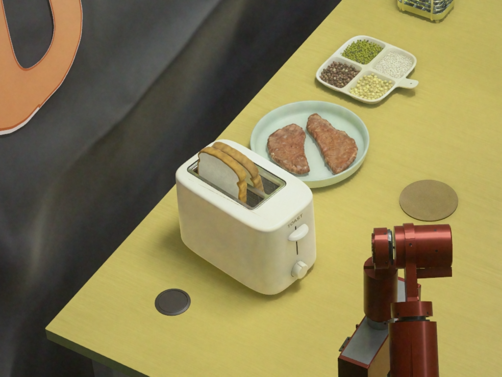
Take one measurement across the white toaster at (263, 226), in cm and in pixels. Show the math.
Real size: about 26.9 cm
Edge pixels: (176, 170), (315, 260)
Size in pixels = sqrt((315 - 176)^2 + (260 - 170)^2) = 166 px
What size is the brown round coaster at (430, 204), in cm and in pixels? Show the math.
Real size: about 10.0 cm
Edge pixels: (399, 200), (458, 200)
Size in pixels = 458 - 399 = 59 px
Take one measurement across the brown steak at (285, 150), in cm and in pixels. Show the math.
Real size: about 6.3 cm
Edge pixels: (268, 152), (303, 148)
Size in pixels = sqrt((303 - 268)^2 + (152 - 148)^2) = 35 px
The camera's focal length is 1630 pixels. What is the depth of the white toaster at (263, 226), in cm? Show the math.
Depth = focal length * real size / size in pixels = 1630 * 26.9 / 166 = 264.1 cm
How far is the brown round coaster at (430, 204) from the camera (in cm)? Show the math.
Depth = focal length * real size / size in pixels = 1630 * 10.0 / 59 = 276.3 cm
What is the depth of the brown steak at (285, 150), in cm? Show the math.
Depth = focal length * real size / size in pixels = 1630 * 6.3 / 35 = 293.4 cm
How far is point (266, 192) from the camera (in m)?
2.654
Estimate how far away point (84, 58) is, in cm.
258.3
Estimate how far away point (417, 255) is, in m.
2.001
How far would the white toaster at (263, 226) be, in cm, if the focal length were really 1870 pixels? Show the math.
Depth = focal length * real size / size in pixels = 1870 * 26.9 / 166 = 303.0 cm
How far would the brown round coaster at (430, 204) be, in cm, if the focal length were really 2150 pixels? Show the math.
Depth = focal length * real size / size in pixels = 2150 * 10.0 / 59 = 364.4 cm
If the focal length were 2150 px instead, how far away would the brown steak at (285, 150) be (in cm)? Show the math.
Depth = focal length * real size / size in pixels = 2150 * 6.3 / 35 = 387.0 cm
